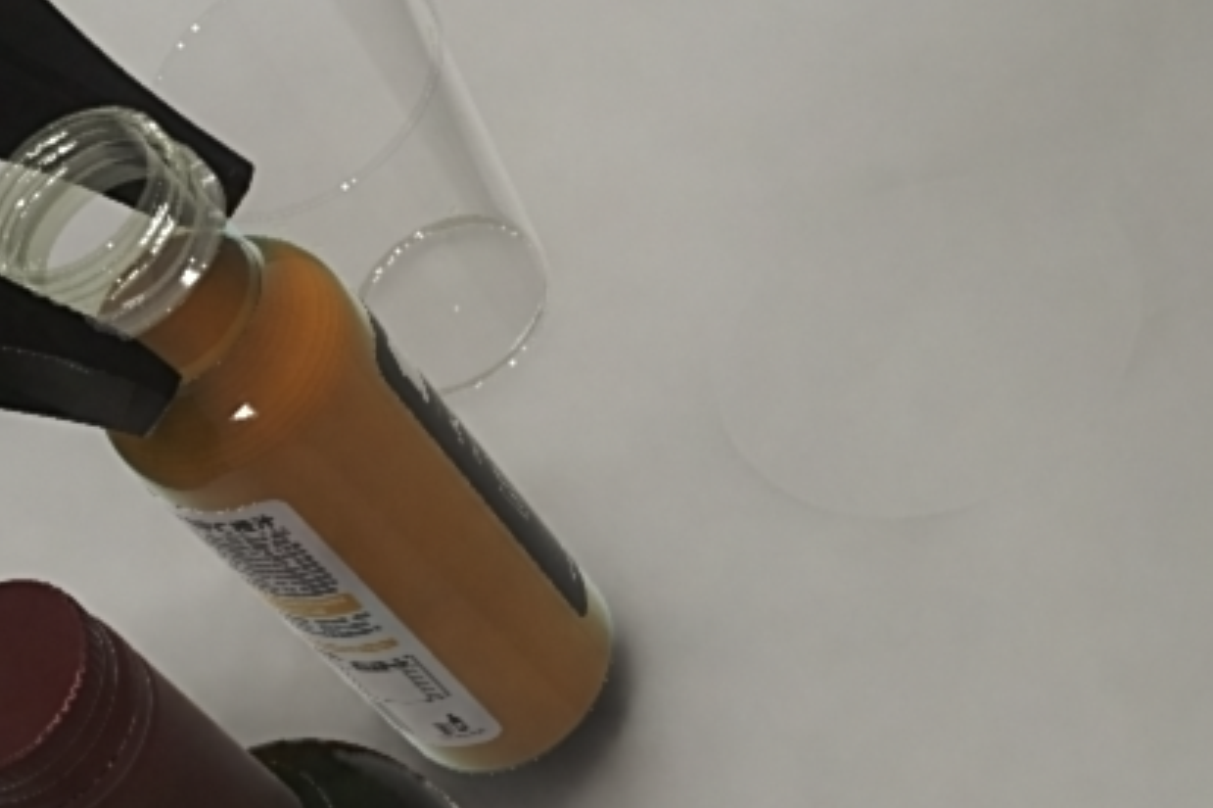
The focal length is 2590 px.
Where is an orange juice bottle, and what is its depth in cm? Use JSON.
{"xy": [268, 359], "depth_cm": 45.8}
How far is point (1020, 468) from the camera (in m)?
0.571
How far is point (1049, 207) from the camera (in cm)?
60.3
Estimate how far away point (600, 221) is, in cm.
65.2
